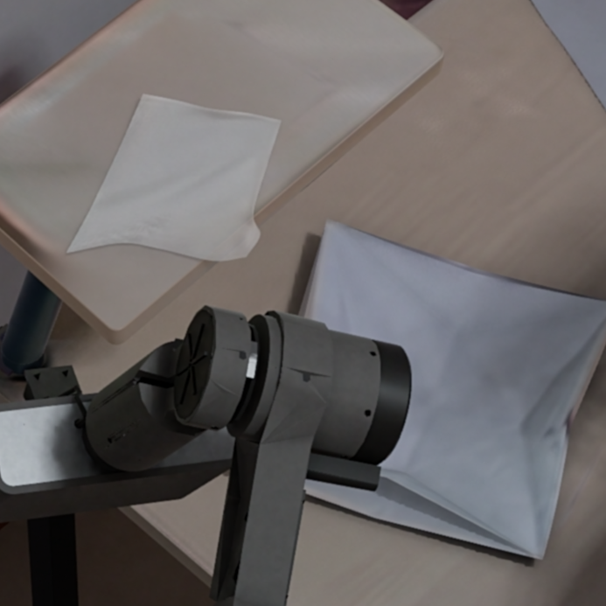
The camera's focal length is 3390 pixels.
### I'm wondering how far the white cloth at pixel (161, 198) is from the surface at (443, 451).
0.29 meters.

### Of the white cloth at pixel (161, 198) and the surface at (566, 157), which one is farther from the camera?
The surface at (566, 157).

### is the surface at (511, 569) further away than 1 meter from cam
Yes.

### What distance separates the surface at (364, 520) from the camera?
2.20 meters.

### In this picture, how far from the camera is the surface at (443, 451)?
2.22 meters.

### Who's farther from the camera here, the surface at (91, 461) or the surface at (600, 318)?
The surface at (600, 318).

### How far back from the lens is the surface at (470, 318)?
2.27 meters.

